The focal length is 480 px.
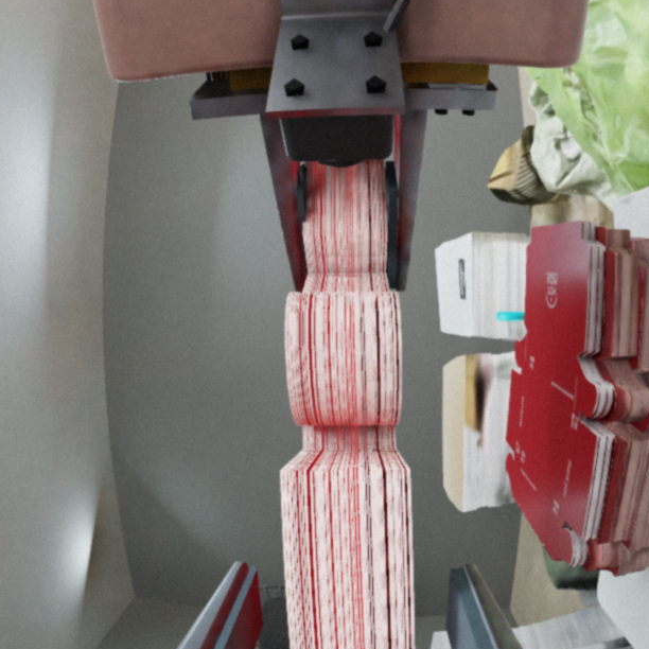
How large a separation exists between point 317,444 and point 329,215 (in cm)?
7.6

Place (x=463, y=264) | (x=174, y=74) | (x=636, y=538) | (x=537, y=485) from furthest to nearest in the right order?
(x=463, y=264)
(x=537, y=485)
(x=636, y=538)
(x=174, y=74)

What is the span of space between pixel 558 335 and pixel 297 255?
0.402m

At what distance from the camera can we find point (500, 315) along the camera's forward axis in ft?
3.864

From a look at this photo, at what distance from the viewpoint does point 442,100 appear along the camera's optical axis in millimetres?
118

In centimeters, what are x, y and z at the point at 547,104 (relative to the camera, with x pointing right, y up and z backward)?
(75.0, 73.8, -138.1)

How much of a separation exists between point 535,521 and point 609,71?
700 mm

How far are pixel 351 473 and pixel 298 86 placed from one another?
0.268 feet

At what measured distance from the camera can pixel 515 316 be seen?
1.172 metres

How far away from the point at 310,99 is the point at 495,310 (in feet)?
4.150

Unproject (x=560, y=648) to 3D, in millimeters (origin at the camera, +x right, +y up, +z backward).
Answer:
(844, -1248, -1376)

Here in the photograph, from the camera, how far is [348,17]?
9.7 cm

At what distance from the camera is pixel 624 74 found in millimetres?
595

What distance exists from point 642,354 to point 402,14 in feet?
1.389

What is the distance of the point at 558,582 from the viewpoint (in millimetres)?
1378

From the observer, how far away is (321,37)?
0.094 m

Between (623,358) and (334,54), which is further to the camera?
(623,358)

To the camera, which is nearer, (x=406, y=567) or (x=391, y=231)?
(x=406, y=567)

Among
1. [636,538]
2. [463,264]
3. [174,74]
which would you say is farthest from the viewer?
[463,264]

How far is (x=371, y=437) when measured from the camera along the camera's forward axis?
14.7 centimetres

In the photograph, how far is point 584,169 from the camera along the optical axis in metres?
1.266

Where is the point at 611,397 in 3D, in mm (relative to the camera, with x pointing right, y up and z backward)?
(256, -71, -377)
